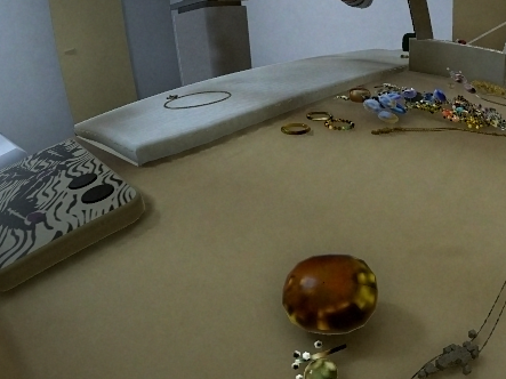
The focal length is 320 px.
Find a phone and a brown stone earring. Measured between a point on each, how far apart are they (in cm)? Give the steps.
Phone: at (41, 227), depth ≈ 11.4 cm
Brown stone earring: at (348, 287), depth ≈ 6.9 cm
Difference in the image plane ≈ 11.4 cm
Depth difference = 11.4 - 6.9 = 4.5 cm
Distance = sqrt(difference in the image plane^2 + depth difference^2) = sqrt(11.4^2 + 4.5^2) = 12.3 cm
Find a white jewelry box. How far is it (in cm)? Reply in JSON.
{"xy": [486, 65], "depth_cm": 37.1}
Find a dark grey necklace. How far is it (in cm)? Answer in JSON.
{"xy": [451, 359], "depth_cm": 6.2}
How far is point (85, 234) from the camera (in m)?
0.11
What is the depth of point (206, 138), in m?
0.20
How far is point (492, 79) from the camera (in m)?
0.38
